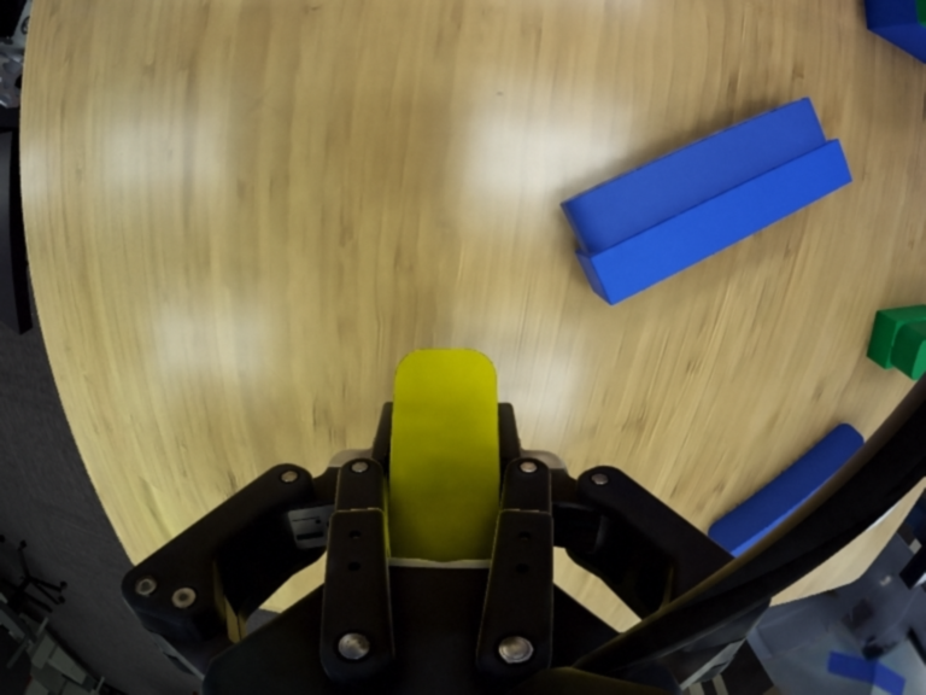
Is the long blue block seen at [773, 163] right of the gripper or left of it?
[a] right
[b] left
a
The long blue block seen at [773, 163] - up or down from the tool axis in the wrist image?
[a] down
[b] up
b
Determine if the end effector, advanced 20 millimetres along its pointing direction, would still be short of the long blue block seen at [773, 163].
[a] No
[b] Yes
a
